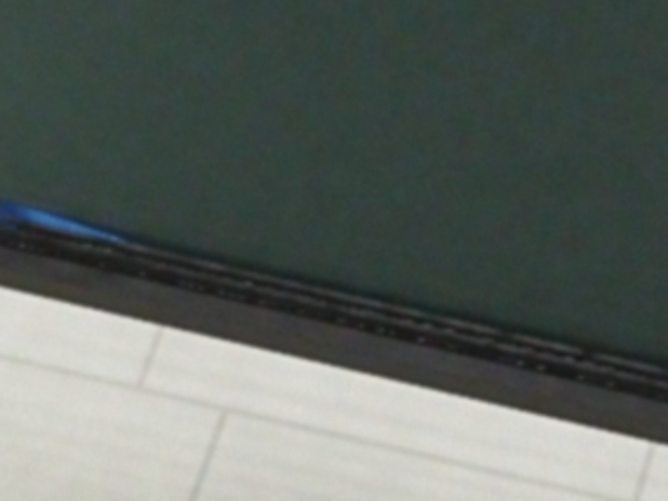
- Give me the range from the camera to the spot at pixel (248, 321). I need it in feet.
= 14
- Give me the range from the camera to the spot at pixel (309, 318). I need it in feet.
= 14
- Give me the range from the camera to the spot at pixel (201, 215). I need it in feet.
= 14
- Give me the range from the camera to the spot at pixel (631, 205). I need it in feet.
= 13
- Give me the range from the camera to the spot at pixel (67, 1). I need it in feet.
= 14
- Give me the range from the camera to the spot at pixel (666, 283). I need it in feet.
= 14
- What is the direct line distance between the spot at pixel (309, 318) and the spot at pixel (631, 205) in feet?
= 1
